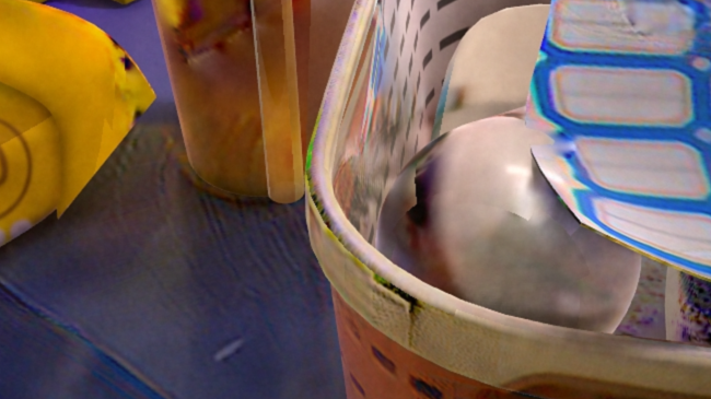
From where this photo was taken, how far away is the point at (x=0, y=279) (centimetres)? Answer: roughly 35.6 cm
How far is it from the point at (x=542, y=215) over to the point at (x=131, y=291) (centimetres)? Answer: roughly 17.6 cm
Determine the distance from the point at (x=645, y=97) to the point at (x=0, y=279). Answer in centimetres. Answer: roughly 21.2 cm
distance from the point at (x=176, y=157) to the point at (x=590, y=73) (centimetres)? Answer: roughly 20.4 cm
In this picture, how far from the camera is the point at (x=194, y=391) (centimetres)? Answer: roughly 31.9 cm
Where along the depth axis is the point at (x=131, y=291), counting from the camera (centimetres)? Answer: roughly 35.2 cm
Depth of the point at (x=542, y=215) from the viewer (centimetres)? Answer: roughly 20.8 cm
